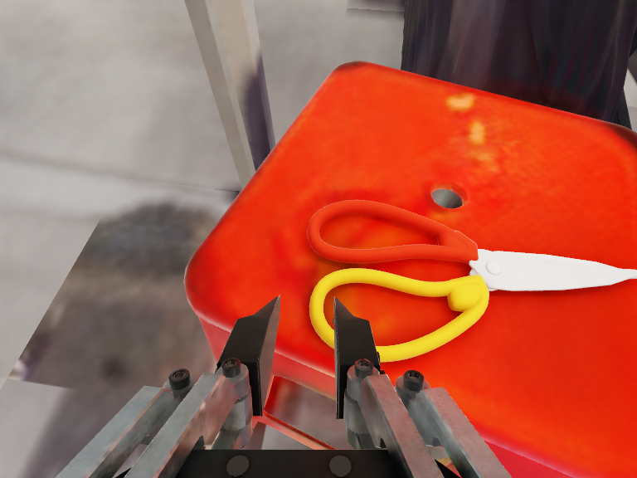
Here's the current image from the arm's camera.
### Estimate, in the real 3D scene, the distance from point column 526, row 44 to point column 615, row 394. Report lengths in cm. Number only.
26

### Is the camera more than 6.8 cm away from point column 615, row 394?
yes

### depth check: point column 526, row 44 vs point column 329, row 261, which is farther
point column 526, row 44

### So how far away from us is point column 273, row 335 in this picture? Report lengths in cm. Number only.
13

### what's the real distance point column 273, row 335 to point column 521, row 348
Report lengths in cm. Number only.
13

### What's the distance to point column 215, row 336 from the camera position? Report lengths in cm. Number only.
23

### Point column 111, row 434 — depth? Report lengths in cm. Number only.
6

